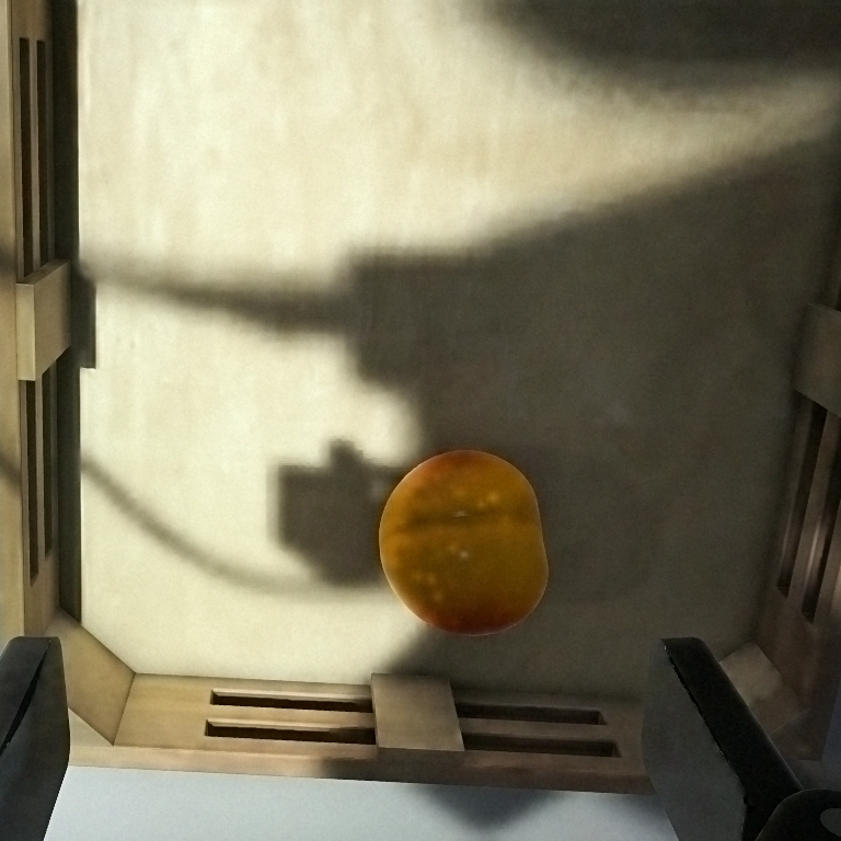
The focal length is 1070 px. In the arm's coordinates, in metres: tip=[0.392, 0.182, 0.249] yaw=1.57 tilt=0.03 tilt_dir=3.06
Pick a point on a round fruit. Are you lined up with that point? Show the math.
Round fruit: pixel (474, 521)
Spot straight below the gripper: (332, 343)
Gap right in the image ≈ 0.043 m
Gap up in the image ≈ -0.044 m
Image right, in the arm's axes = (cos(yaw), sin(yaw)) = (cos(1.57), sin(1.57)) = (0.001, 1.000)
Image up, in the arm's axes = (-sin(yaw), cos(yaw)) = (-1.000, 0.001)
Move = gap right × image right + gap up × image up = 0.043 × (0.001, 1.000) + (-0.044) × (-1.000, 0.001) = (0.044, 0.043) m
New position = tip + move = (0.392, 0.182) + (0.044, 0.043) = (0.436, 0.225) m
Distance to move = √(0.044² + 0.043²) = 0.062 m
Lined up (within 0.02 m)? 0.062 ≥ 0.02, so no
